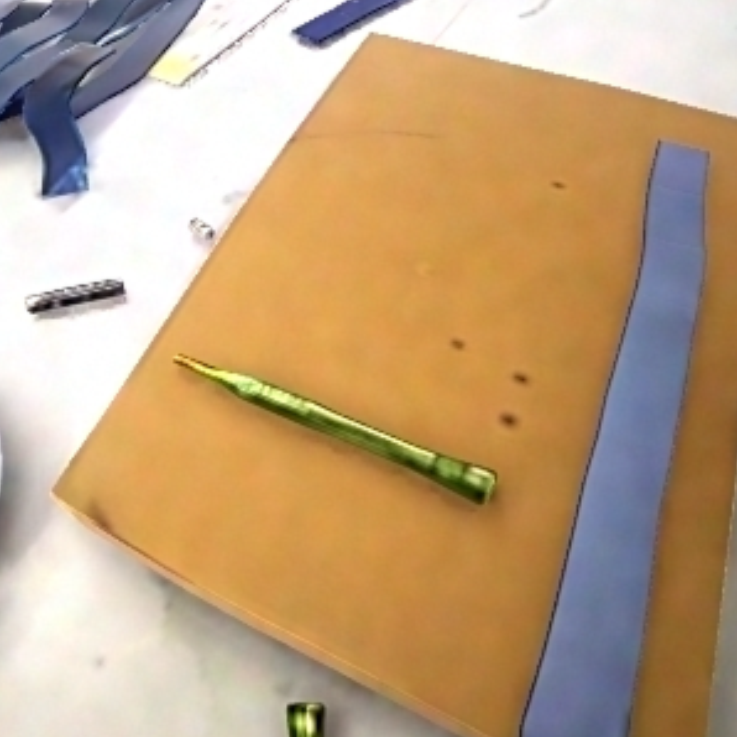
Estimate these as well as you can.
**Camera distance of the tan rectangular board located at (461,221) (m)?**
~0.221 metres

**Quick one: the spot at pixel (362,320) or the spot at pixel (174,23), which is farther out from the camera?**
the spot at pixel (174,23)

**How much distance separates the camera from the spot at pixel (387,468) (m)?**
~0.155 metres

